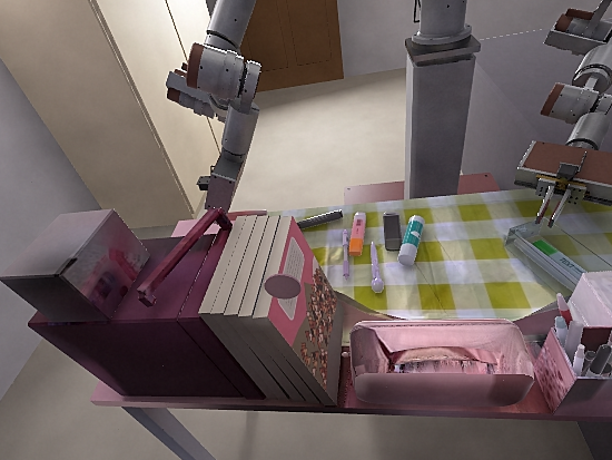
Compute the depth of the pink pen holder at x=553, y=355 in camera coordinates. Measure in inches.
17.4 inches

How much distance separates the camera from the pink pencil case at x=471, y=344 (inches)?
17.5 inches

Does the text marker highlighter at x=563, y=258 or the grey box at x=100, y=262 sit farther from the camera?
The text marker highlighter

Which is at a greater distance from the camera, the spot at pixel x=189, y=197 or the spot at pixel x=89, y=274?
The spot at pixel x=189, y=197

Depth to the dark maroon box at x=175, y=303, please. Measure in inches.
16.7 inches

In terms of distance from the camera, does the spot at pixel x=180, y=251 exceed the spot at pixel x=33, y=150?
No

